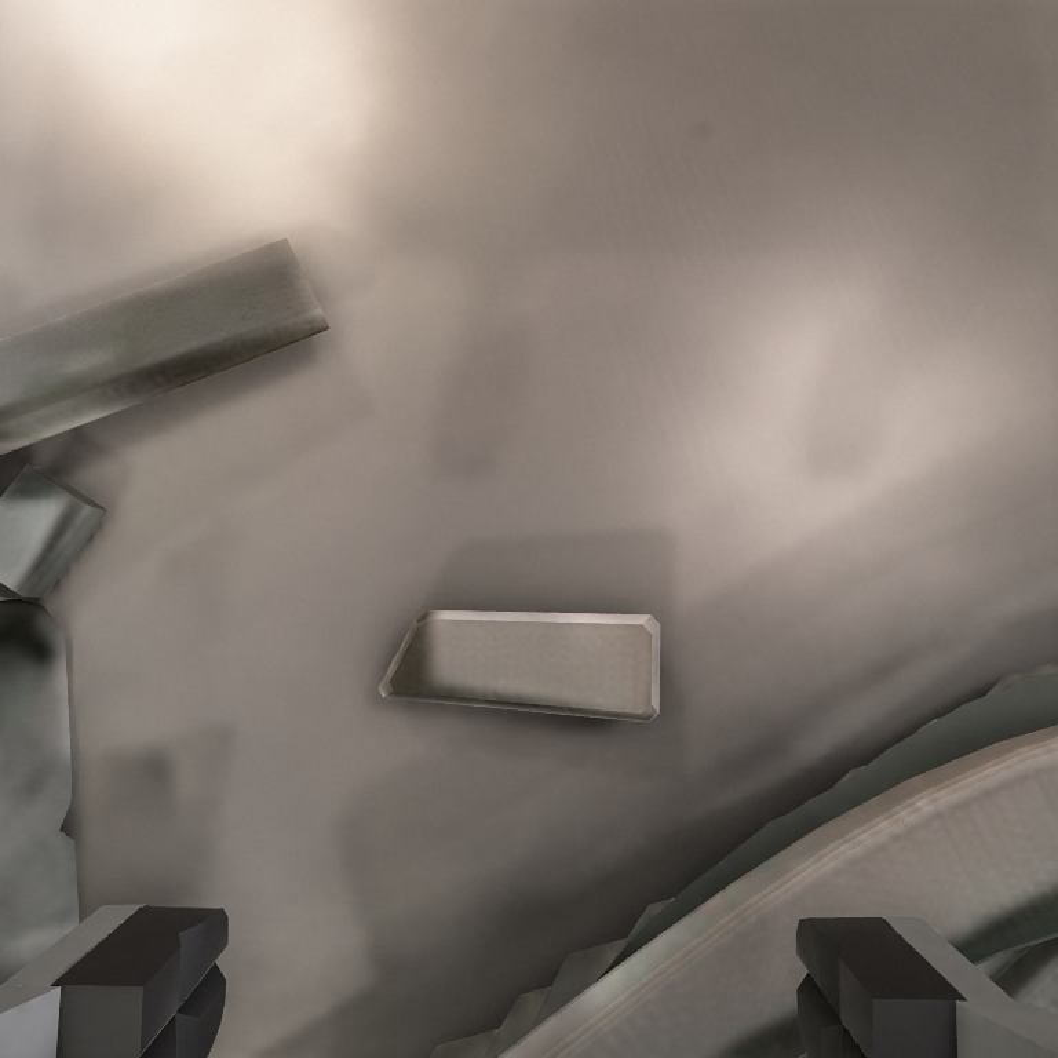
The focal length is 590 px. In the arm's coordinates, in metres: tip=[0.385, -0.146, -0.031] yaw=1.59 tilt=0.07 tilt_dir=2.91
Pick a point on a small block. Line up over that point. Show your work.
Small block: at (485, 655)
Going straight down, the gripper lands at: (514, 816)
Error right in the image ~ -0.006 m
Error up in the image ~ 0.036 m
Image right, in the arm's axes = (cos(yaw), sin(yaw)) = (cos(1.59), sin(1.59)) = (-0.019, 1.000)
Image up, in the arm's axes = (-sin(yaw), cos(yaw)) = (-1.000, -0.019)
Move = error right * image right + error up * image up = -0.006 * (-0.019, 1.000) + 0.036 * (-1.000, -0.019) = (-0.036, -0.007) m
Target = tip + move = (0.385, -0.146) + (-0.036, -0.007) = (0.349, -0.153) m
Distance to move = sqrt((-0.036)**2 + (-0.007)**2) = 0.037 m
Lined up to begin with (within 0.02 m)? 0.037 >= 0.02, so no
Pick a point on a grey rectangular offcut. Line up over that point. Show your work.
Grey rectangular offcut: at (247, 288)
Going straight down, the gripper lands at: (514, 816)
Error right in the image ~ -0.064 m
Error up in the image ~ 0.118 m
Image right, in the arm's axes = (cos(yaw), sin(yaw)) = (cos(1.59), sin(1.59)) = (-0.019, 1.000)
Image up, in the arm's axes = (-sin(yaw), cos(yaw)) = (-1.000, -0.019)
Move = error right * image right + error up * image up = -0.064 * (-0.019, 1.000) + 0.118 * (-1.000, -0.019) = (-0.117, -0.066) m
Target = tip + move = (0.385, -0.146) + (-0.117, -0.066) = (0.268, -0.212) m
Distance to move = sqrt((-0.117)**2 + (-0.066)**2) = 0.134 m
Lined up to begin with (within 0.02 m)? 0.134 >= 0.02, so no
